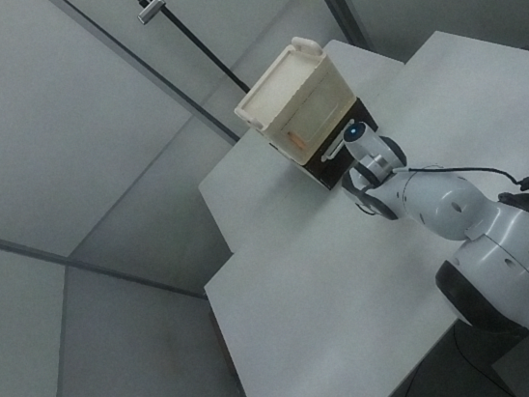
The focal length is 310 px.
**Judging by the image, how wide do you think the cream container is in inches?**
13.3 inches.

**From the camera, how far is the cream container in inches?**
42.8 inches.

